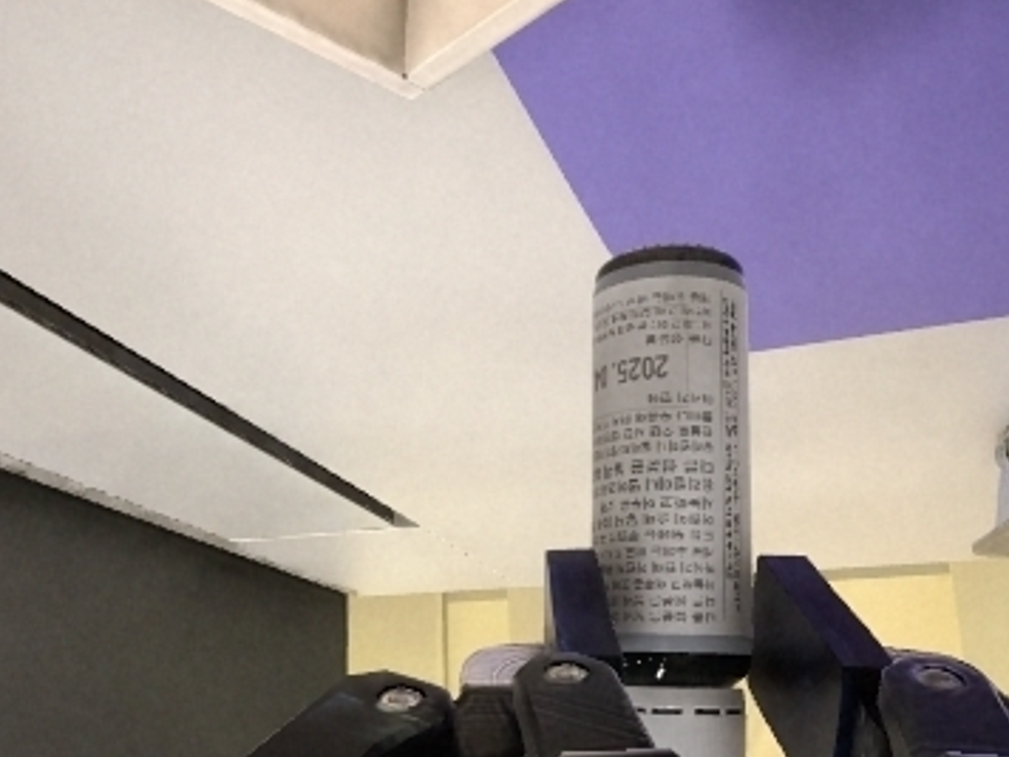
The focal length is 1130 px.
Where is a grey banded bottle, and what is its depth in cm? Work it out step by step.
Pixel: (650, 494)
Opposite edges: (673, 244), (673, 686)
Span in pixels = 686 − 244 = 442 px
True span ≈ 6.4 cm
Distance from the camera = focal length × true span / span in pixels = 1130 × 6.4 / 442 = 16.4 cm
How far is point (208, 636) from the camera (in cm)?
87.3
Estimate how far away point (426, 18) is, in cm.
23.9
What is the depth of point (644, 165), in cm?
32.8
